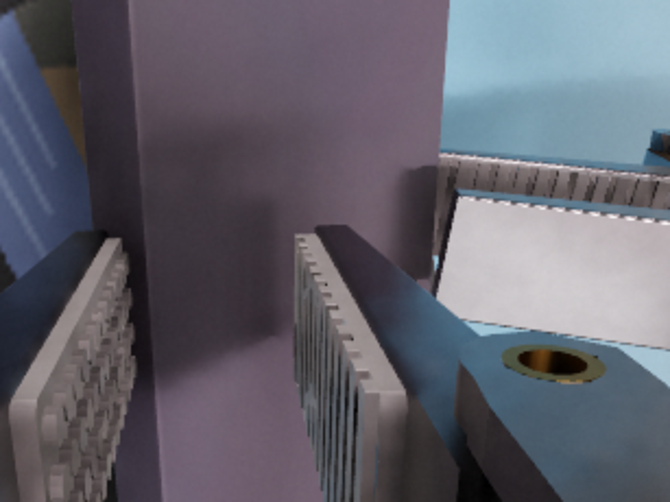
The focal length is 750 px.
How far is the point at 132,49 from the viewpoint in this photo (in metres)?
0.094

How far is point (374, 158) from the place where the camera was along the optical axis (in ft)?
0.471

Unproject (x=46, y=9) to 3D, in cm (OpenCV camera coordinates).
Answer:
(-5.2, -4.3, 13.3)

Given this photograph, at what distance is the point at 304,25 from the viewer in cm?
12.1

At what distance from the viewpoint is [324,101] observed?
0.421 feet

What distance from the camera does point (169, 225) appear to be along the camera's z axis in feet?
0.339

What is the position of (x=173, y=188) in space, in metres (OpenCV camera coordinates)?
(-0.023, -0.008, 0.103)

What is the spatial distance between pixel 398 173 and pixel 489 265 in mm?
27

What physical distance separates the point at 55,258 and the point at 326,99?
5.8cm

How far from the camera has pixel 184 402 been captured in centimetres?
11.1

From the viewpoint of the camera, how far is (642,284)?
5.47 inches

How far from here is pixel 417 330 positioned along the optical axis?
0.217ft

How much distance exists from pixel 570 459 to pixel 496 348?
0.014 metres

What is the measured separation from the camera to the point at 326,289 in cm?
8.0

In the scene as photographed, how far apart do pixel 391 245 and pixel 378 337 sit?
0.089 metres

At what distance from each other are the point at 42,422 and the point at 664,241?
114 mm

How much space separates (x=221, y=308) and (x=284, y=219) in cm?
1.9

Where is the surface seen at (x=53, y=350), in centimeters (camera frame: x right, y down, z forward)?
(-2.4, 0.8, 6.1)
